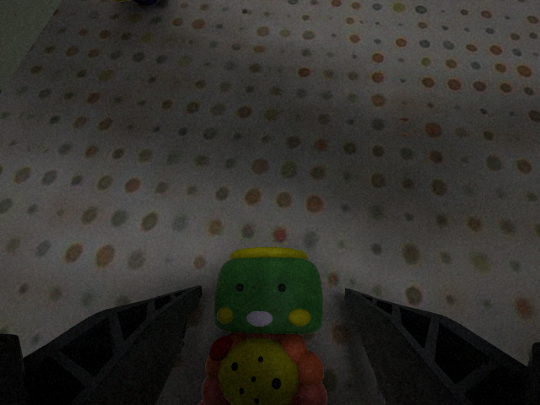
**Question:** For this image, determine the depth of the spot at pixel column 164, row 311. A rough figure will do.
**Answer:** About 8 cm.

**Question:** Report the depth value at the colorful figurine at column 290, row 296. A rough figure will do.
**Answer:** About 10 cm.

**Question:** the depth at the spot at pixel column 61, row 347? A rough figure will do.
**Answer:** About 6 cm.

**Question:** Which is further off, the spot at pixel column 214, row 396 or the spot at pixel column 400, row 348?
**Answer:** The spot at pixel column 214, row 396.

